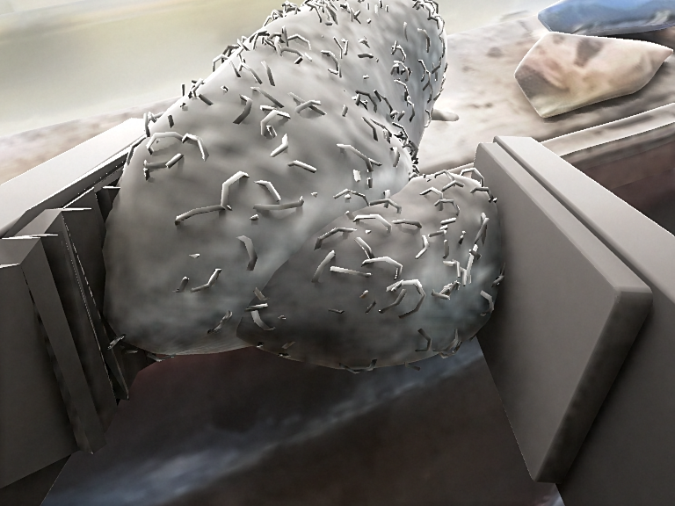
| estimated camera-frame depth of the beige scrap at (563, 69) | 0.16 m. |
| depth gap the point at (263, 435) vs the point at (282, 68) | 0.08 m. |
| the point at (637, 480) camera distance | 0.04 m. |
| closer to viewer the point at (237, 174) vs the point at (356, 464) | The point at (237, 174). |
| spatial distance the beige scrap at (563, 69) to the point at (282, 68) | 0.14 m. |
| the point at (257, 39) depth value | 0.07 m. |
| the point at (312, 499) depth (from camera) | 0.15 m. |
